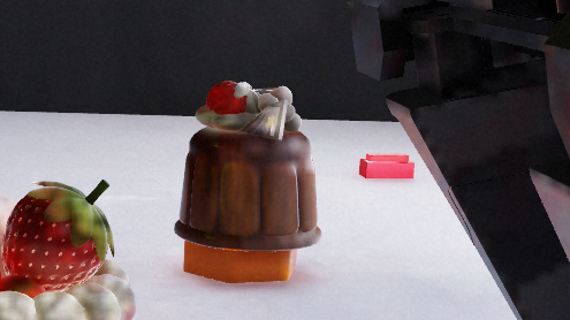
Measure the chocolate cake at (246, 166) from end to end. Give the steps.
True size: about 5.5 cm
Opposite edges: (185, 160), (315, 173)
Apparent size = sqrt((315 - 185)^2 + (173 - 160)^2) = 131 px
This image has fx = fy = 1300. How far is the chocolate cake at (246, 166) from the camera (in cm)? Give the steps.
Distance from the camera = focal length * true size / apparent size = 1300 * 5.5 / 131 = 54.6 cm
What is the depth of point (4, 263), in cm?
30.5
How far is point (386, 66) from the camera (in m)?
0.31
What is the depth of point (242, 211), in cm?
53.4
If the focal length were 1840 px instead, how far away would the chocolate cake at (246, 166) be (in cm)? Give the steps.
Distance from the camera = focal length * true size / apparent size = 1840 * 5.5 / 131 = 77.3 cm
